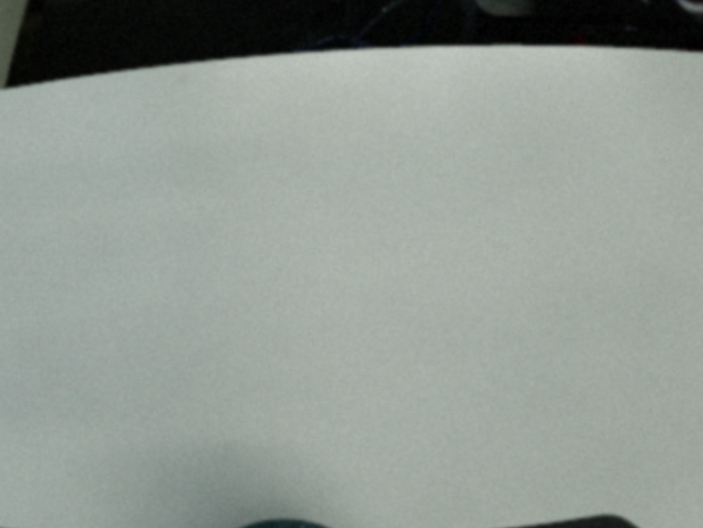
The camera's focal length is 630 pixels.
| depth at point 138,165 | 45 cm |
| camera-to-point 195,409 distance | 37 cm |
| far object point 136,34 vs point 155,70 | point 136,34 |
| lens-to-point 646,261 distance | 45 cm |
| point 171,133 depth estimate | 46 cm |
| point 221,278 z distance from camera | 41 cm |
